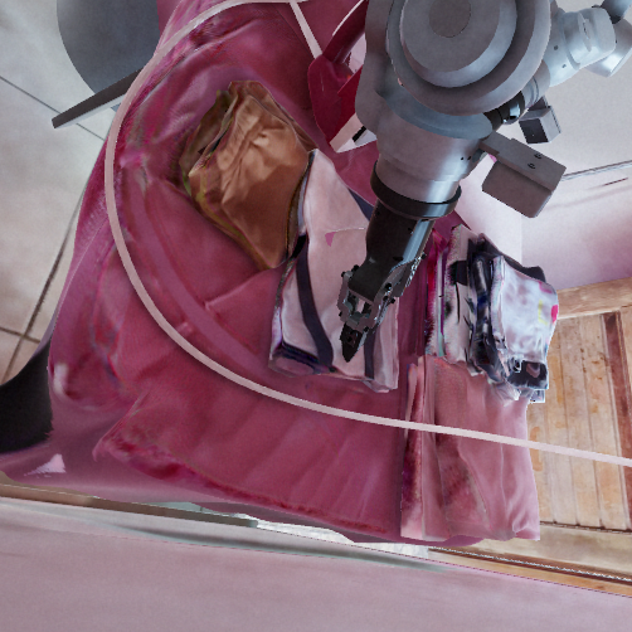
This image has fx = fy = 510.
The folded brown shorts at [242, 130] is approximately 12 cm in width.
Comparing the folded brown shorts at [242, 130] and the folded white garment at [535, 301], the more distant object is the folded white garment.
